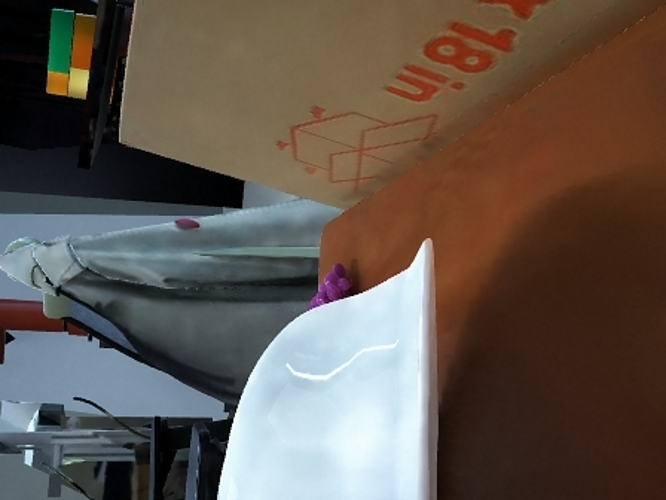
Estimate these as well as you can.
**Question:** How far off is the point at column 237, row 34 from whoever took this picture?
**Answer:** about 0.342 metres

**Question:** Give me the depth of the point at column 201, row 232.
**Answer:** about 1.157 metres

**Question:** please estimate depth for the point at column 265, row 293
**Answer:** about 1.182 metres

